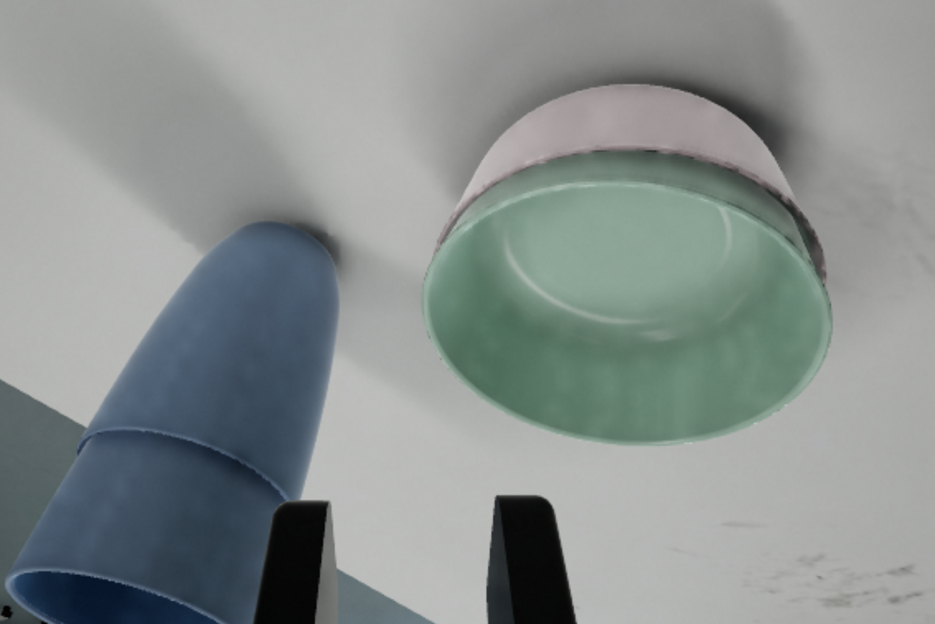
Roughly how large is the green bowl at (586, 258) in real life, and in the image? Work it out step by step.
Real size ≈ 11.3 cm
Opposite edges: (422, 298), (829, 298)
Size in the image = 829 - 422 = 407 px
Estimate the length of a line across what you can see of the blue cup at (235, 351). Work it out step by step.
Real size ≈ 6.6 cm
Opposite edges: (147, 332), (331, 372)
Size in the image = √((331 - 147)² + (372 - 332)²) = 188 px
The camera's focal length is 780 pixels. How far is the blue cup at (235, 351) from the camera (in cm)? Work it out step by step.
Distance from the camera = focal length · real size / size in the image = 780 · 6.6 / 188 = 27.4 cm
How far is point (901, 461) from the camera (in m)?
0.351
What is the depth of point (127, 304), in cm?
38.0
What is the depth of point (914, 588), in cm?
43.6
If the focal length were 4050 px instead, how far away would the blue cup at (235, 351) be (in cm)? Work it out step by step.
Distance from the camera = focal length · real size / size in the image = 4050 · 6.6 / 188 = 142.2 cm
